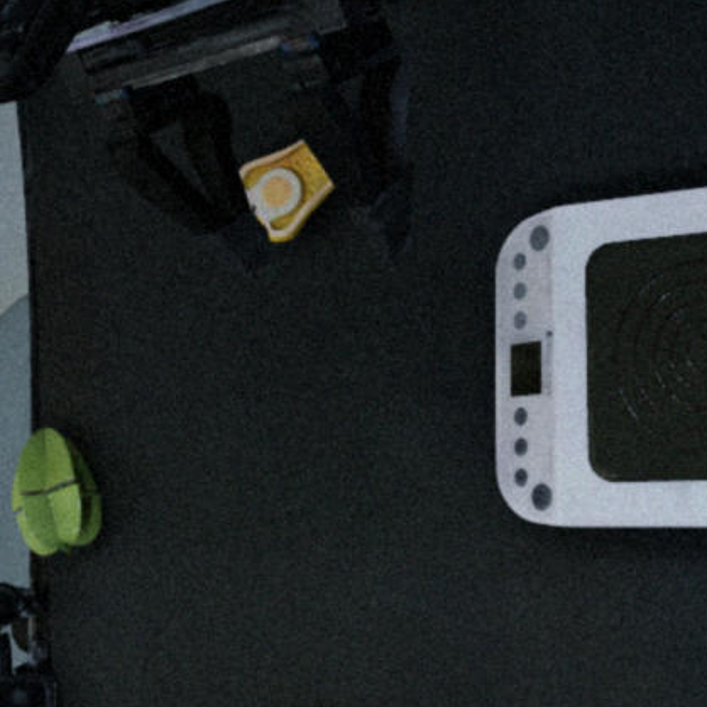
> Give your best guess for how wide the green toy star fruit near (x=66, y=511) is.
approximately 4.8 cm
> What distance separates the green toy star fruit near (x=66, y=511) from the camera?
approximately 78.1 cm
